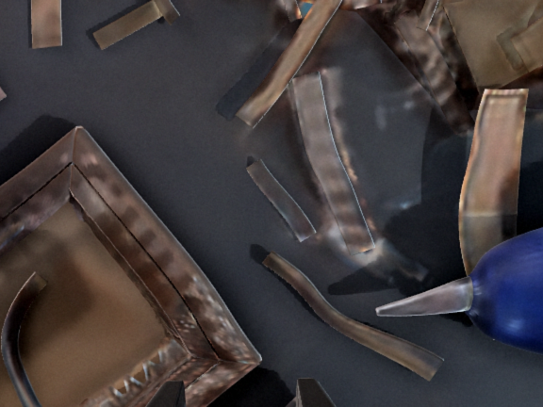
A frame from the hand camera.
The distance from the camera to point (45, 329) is fifteen centimetres.
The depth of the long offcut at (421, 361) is fifteen centimetres.
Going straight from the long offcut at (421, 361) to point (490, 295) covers two centimetres.
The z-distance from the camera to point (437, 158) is sixteen centimetres.
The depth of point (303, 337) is sixteen centimetres.
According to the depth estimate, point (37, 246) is fifteen centimetres from the camera.
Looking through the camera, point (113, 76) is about sixteen centimetres away.
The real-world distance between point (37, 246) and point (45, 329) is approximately two centimetres.
